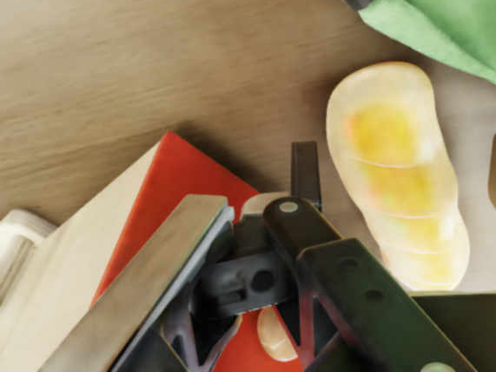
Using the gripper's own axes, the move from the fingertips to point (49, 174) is 13.1 centimetres left, 2.9 centimetres down and 4.4 centimetres forward.
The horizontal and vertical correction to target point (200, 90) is 6.3 centimetres left and 1.6 centimetres up.
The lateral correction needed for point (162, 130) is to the left.
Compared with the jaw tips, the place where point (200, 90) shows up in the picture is higher.
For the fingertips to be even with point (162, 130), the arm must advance 2.6 centimetres.
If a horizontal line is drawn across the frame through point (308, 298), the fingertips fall above it.
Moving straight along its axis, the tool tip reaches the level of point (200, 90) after 1.7 centimetres.
